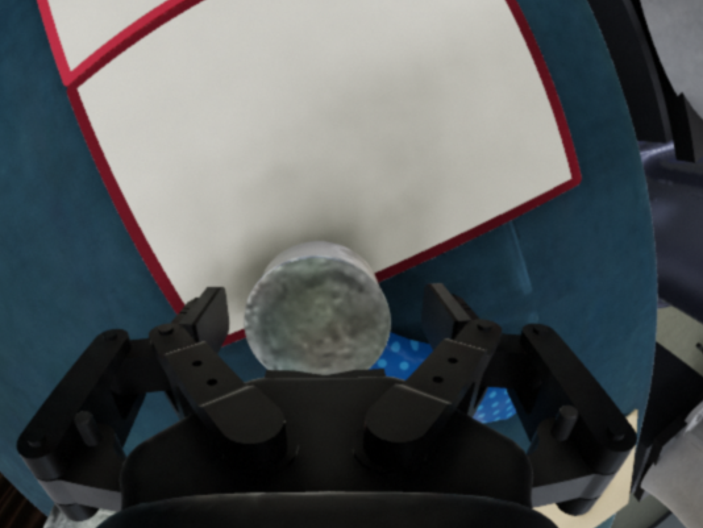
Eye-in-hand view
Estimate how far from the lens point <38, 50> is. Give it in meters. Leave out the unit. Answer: 0.107
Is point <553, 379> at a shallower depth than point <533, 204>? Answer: yep
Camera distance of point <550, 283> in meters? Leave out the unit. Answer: 0.177
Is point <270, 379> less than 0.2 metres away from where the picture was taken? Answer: yep
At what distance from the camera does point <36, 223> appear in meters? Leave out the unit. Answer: 0.138
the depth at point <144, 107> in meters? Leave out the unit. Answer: 0.125
